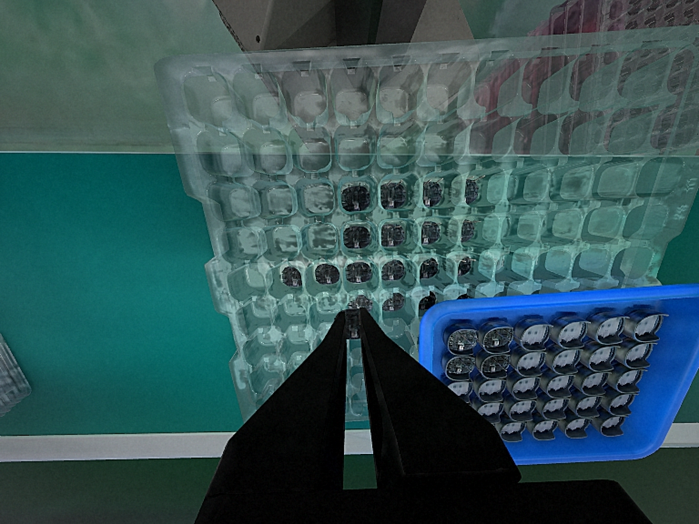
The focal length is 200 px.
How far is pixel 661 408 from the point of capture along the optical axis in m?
0.175

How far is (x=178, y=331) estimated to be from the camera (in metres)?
0.205

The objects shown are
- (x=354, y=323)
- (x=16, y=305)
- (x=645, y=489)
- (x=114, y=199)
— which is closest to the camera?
(x=354, y=323)

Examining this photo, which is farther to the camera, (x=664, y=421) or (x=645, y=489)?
(x=645, y=489)

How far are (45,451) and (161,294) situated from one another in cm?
27.3

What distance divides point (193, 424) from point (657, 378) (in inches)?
18.03

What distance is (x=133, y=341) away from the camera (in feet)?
0.678

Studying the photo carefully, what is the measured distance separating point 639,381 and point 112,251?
1.601 feet

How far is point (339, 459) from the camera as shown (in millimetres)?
75

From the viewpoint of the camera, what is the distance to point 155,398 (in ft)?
0.743

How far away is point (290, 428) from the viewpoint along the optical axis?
1.66 inches

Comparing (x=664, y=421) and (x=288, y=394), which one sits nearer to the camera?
(x=288, y=394)

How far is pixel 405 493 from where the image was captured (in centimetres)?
3.3

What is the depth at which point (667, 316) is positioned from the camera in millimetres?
159

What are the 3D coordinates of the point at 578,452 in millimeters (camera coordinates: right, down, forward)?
(212, 176, 189)

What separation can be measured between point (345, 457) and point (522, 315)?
0.285 metres

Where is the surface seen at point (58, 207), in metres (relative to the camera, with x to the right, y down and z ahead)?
(-0.245, -0.046, 0.172)

